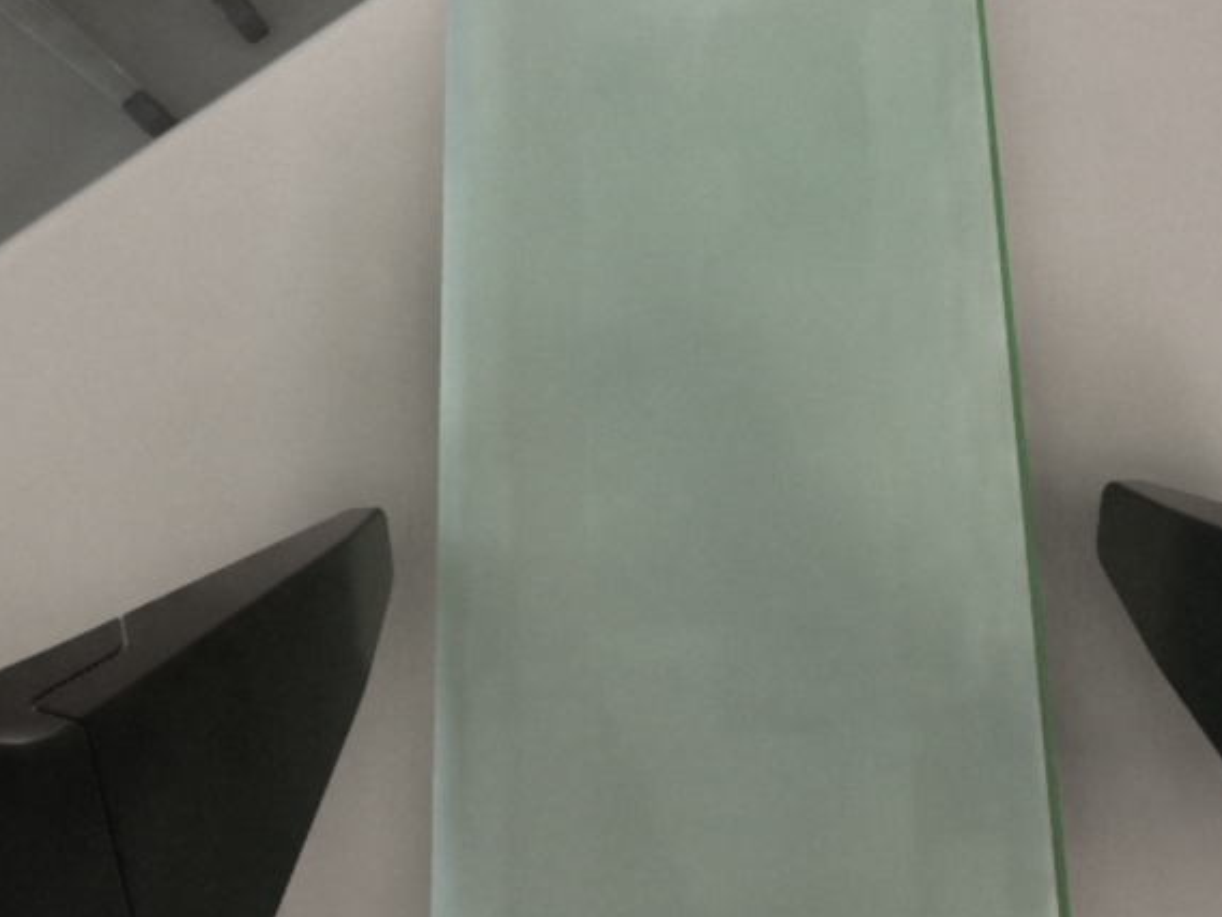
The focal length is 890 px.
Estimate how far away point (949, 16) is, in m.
0.101
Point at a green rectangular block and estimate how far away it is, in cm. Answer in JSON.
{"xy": [810, 724], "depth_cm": 8.8}
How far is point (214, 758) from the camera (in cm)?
7.1
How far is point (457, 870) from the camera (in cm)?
8.8
